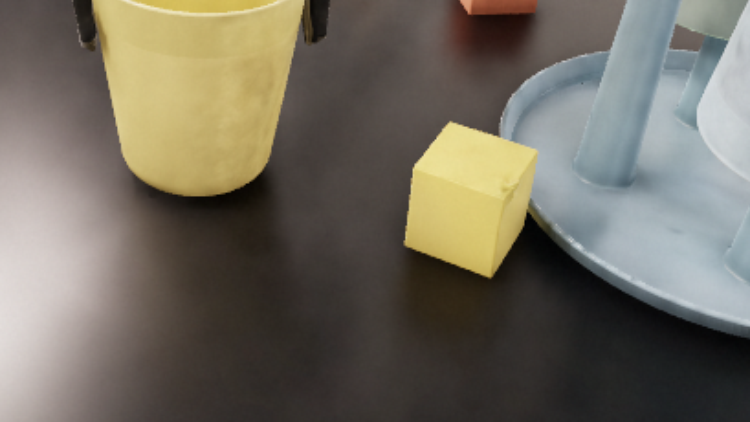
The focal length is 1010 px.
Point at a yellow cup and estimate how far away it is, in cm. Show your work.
Location: (198, 118)
Edge pixels: (102, 57), (291, 57)
Apparent size = 291 − 102 = 189 px
True size ≈ 6.5 cm
Distance = focal length × true size / apparent size = 1010 × 6.5 / 189 = 34.7 cm
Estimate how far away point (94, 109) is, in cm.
41.9
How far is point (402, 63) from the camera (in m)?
0.465
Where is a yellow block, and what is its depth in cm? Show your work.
Location: (485, 184)
Edge pixels: (446, 262), (489, 134)
Apparent size = √((489 − 446)² + (262 − 134)²) = 135 px
True size ≈ 4.8 cm
Distance = focal length × true size / apparent size = 1010 × 4.8 / 135 = 35.9 cm
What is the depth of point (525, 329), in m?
0.330
